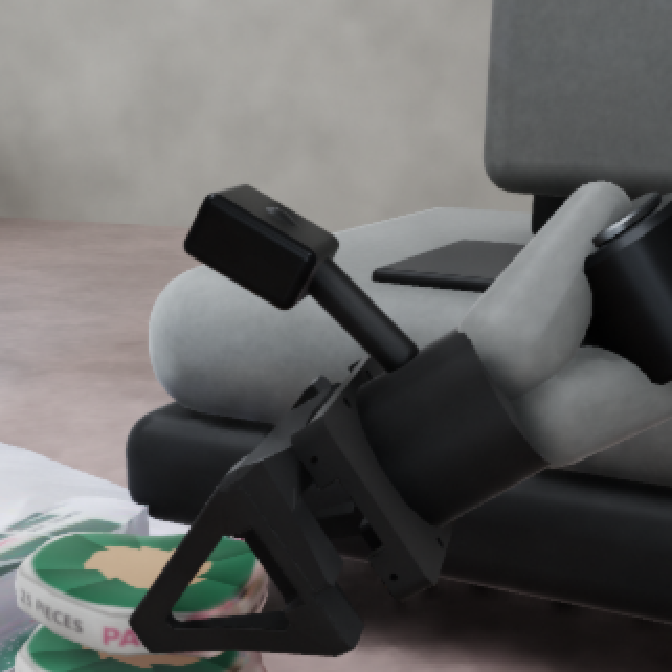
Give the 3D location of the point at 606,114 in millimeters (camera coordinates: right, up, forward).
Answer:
(160, 129, 680)

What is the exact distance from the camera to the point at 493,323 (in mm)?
366

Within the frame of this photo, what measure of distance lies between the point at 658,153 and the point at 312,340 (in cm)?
23.6

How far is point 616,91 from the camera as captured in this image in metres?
0.68

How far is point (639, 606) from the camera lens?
21.65 inches

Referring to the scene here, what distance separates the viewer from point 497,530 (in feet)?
1.88

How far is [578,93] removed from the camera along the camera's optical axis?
0.69m

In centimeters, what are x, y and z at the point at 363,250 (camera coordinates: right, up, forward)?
(1.8, 5.4, 74.4)

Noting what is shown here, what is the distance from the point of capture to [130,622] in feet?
1.25

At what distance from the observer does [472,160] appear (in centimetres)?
227.9

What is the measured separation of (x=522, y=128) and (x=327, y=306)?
0.36 meters

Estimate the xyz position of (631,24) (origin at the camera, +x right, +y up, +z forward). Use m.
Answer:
(0.170, 0.177, 0.666)

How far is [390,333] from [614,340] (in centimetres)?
7.5

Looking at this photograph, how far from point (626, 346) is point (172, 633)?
0.589 ft

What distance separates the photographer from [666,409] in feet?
1.25

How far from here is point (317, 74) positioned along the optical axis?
232.5cm
